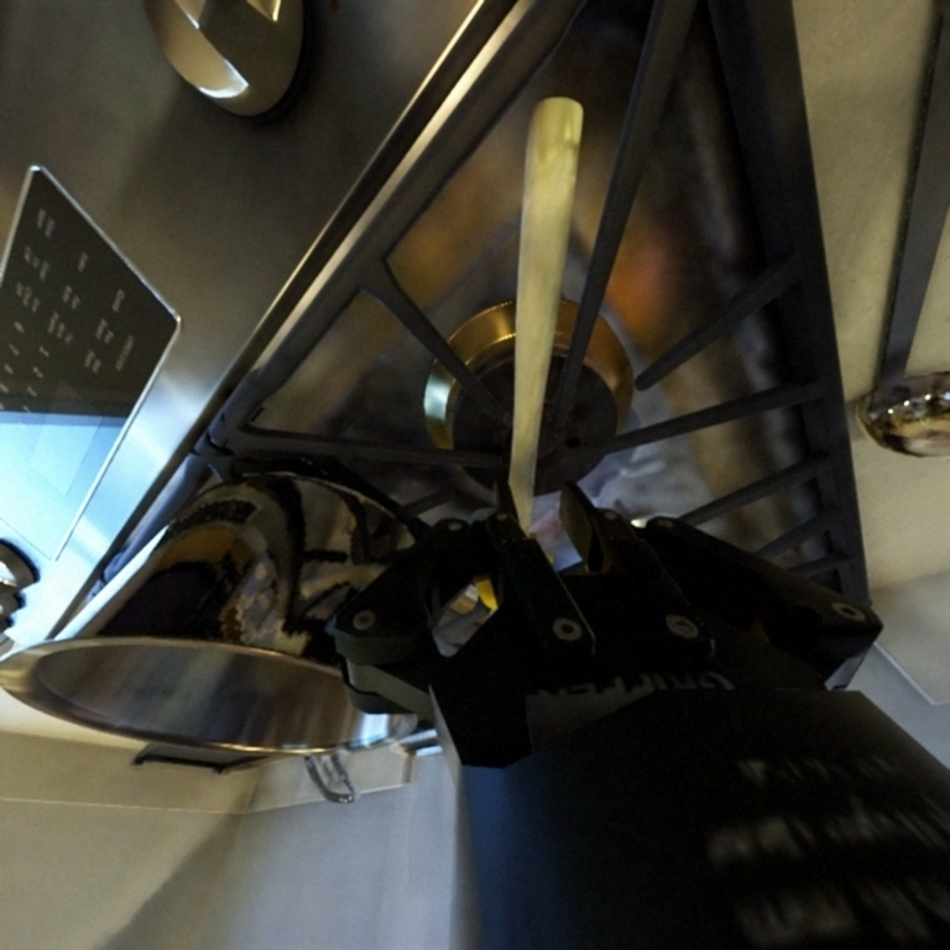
Looking at the wrist feed, should the fingers be moved up or down to point at the surface at (829, 368)? Answer in a sentence.
=> Move up in the image.
How far does the arm still need to advance before the fingertips are even with the surface at (805, 87)? Report lengths in inches. Tell me briefly.
=> Close to 0.7 inches.
Is the surface at (831, 360) inside 3 inches of the manipulator's finger tips? True or false?
=> False.
